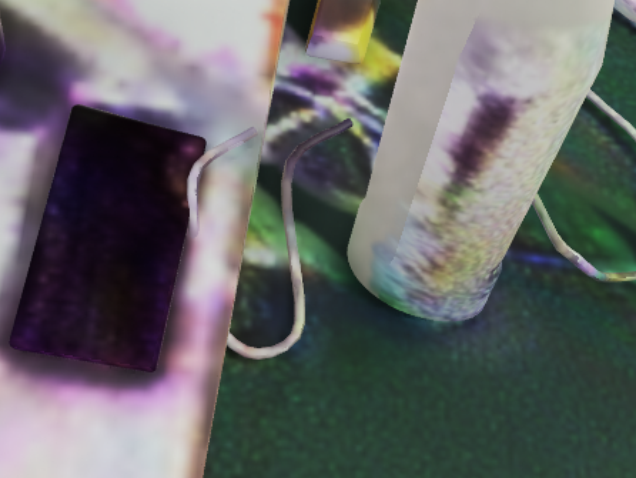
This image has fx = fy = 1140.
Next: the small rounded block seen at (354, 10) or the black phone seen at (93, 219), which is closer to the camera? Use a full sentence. Between the small rounded block seen at (354, 10) and the black phone seen at (93, 219), the lens is nearest to the black phone.
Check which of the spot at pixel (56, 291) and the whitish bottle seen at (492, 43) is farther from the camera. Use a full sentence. Between the whitish bottle seen at (492, 43) and the spot at pixel (56, 291), the one that lies farther from the camera is the spot at pixel (56, 291).
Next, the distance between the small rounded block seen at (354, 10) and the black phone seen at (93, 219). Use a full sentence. A string stretched from the small rounded block seen at (354, 10) to the black phone seen at (93, 219) would measure 228 millimetres.
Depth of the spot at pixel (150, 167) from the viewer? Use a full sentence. The camera sees the spot at pixel (150, 167) at a depth of 607 millimetres.
